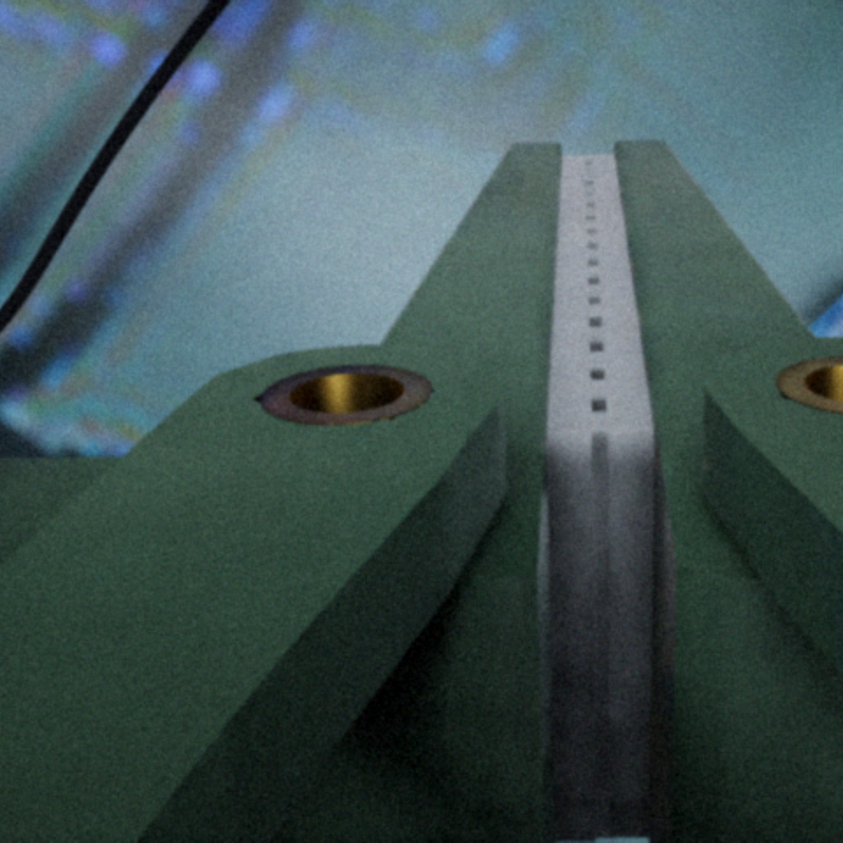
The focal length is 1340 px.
**Looking at the image, is the point at (766, 32) situated on the gripper's left or right?**
Hmm, right.

**Compute the distance along the gripper's forward axis from the finger tips to the point at (766, 32). Measure in metres.**
Looks like 0.117m.

**How deep is the point at (95, 180) relative to the fingertips, in the gripper's pointing direction in metres?**
The point at (95, 180) is 0.090m ahead.

**Where does the point at (374, 225) sit laterally compared with the fingertips in metres?**
Looks like 0.035m to the left.

**Side of the point at (95, 180) with respect to the end effector: left or right?**
Going by the photo, left.

**Forward gap along the gripper's pointing direction between gripper tips and the point at (374, 225) in metres?**
The point at (374, 225) is 0.105m ahead.

